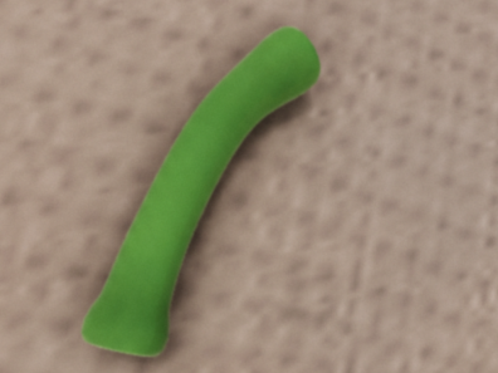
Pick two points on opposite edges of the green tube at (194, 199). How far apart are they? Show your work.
Real span ≈ 7.6 cm
Opposite edges: (109, 349), (293, 27)
Span in pixels = √((293 − 109)² + (349 − 27)²) = 371 px
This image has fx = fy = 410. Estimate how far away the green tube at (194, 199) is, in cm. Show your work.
Depth = focal length × real span ÷ span in pixels = 410 × 7.6 ÷ 371 = 8.4 cm
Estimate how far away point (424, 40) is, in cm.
11.7
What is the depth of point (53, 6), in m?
0.093
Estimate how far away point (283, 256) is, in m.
0.098
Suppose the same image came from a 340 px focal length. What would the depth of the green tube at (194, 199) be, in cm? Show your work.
Depth = focal length × real span ÷ span in pixels = 340 × 7.6 ÷ 371 = 7.0 cm
